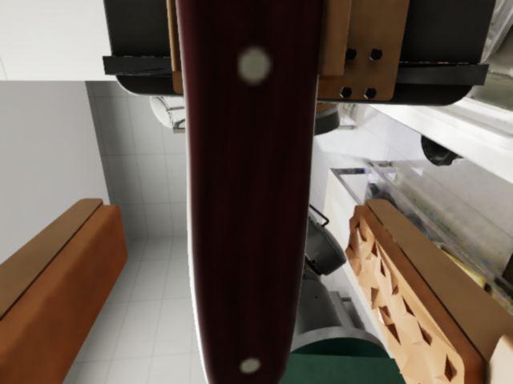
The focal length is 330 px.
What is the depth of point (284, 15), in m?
0.05
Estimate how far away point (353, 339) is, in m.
0.38
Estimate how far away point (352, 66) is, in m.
0.11
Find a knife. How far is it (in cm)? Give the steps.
Position in the image: (253, 250)
Opposite edges: (186, 192), (310, 192)
Span in pixels = 310 − 186 = 124 px
True span ≈ 2.5 cm
Distance from the camera = focal length × true span / span in pixels = 330 × 2.5 / 124 = 6.7 cm
